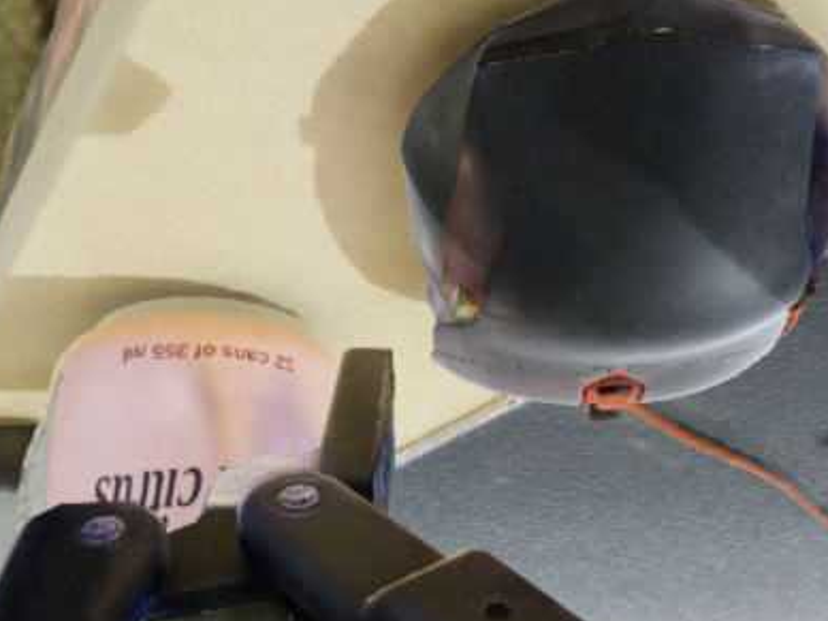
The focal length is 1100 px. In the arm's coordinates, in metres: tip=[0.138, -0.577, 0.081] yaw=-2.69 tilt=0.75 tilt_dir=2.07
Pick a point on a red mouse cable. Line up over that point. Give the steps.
Red mouse cable: pixel (773, 476)
Spot straight below the gripper: (676, 354)
Gap right in the image ≈ 0.063 m
Gap up in the image ≈ -0.168 m
Image right, in the arm's axes = (cos(yaw), sin(yaw)) = (cos(-2.69), sin(-2.69)) = (-0.900, -0.436)
Image up, in the arm's axes = (-sin(yaw), cos(yaw)) = (0.436, -0.900)
Move = gap right × image right + gap up × image up = 0.063 × (-0.900, -0.436) + (-0.168) × (0.436, -0.900) = (-0.130, 0.124) m
Target = tip + move = (0.138, -0.577) + (-0.130, 0.124) = (0.008, -0.453) m
Length of the move = √((-0.130)² + 0.124²) = 0.180 m
Lined up before moving (within 0.02 m)? 0.180 ≥ 0.02, so no
